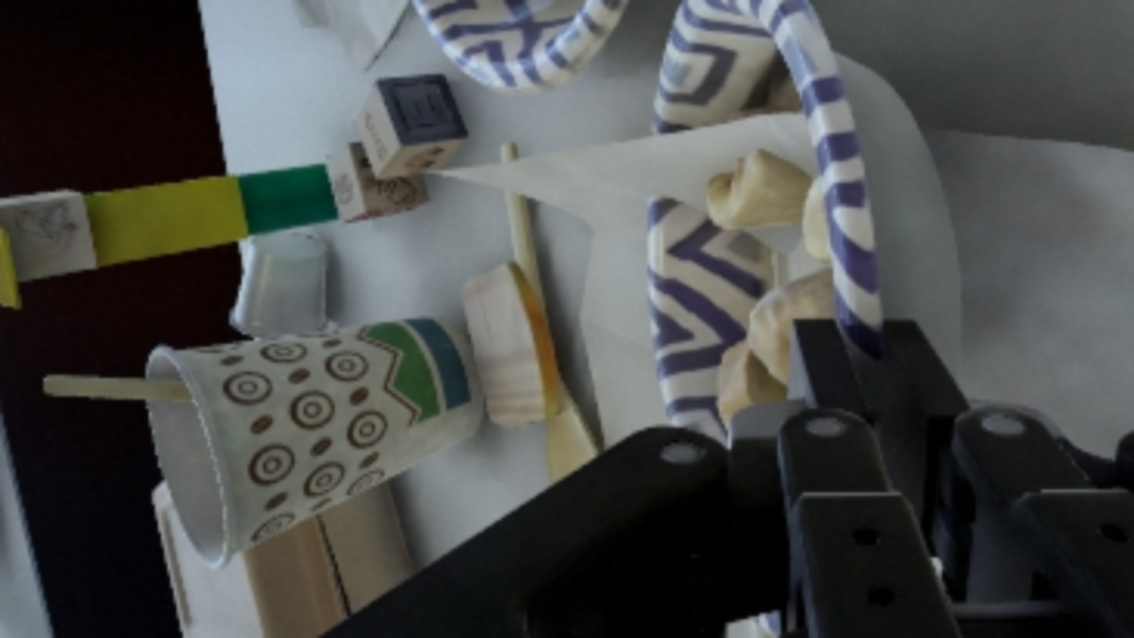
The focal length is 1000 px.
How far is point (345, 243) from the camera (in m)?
0.523
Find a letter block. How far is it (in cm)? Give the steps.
Location: (404, 109)
Edges: (362, 141), (457, 106)
Apparent span = √((457 - 362)² + (141 - 106)²) = 101 px
Physical span ≈ 4.2 cm
Depth = focal length · physical span / apparent span = 1000 · 4.2 / 101 = 41.6 cm
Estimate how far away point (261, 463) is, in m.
0.367
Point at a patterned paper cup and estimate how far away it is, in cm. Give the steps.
Location: (286, 459)
Edges: (158, 461), (479, 424)
Apparent span = √((479 - 158)² + (461 - 424)²) = 323 px
Physical span ≈ 13.2 cm
Depth = focal length · physical span / apparent span = 1000 · 13.2 / 323 = 40.9 cm
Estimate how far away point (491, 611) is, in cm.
9.0
